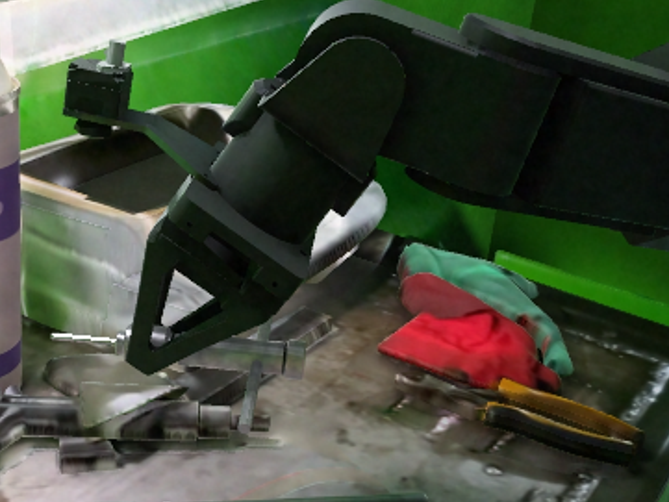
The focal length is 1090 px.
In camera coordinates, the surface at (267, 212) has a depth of nineteen inches.
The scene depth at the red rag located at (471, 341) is thirty-one inches.
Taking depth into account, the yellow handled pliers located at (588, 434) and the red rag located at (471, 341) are five inches apart.
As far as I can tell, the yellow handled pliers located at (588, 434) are twenty-seven inches from the camera.
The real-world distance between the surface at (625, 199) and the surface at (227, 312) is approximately eight inches.
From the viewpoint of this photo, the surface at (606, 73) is nineteen inches away.
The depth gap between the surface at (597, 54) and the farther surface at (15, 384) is seven inches.
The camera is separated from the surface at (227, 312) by twenty inches.
